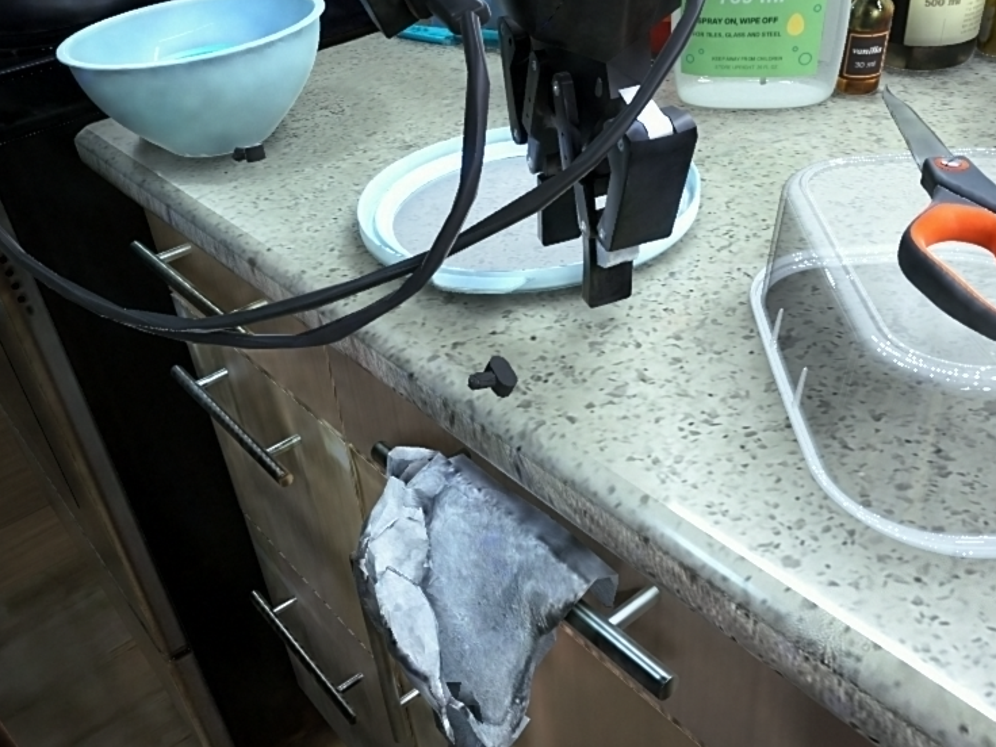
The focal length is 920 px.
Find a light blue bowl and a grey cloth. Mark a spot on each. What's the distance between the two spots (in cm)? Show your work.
Light blue bowl: pixel (179, 94), depth ≈ 58.2 cm
Grey cloth: pixel (424, 571), depth ≈ 43.5 cm
Gap across the image ≈ 31.3 cm
Depth gap = 58.2 - 43.5 = 14.7 cm
Straight-line distance = √(gap across the image² + depth gap²) = √(31.3² + 14.7²) = 34.6 cm
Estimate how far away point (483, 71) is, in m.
0.235
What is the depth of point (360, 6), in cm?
85.5
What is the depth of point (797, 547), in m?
0.299
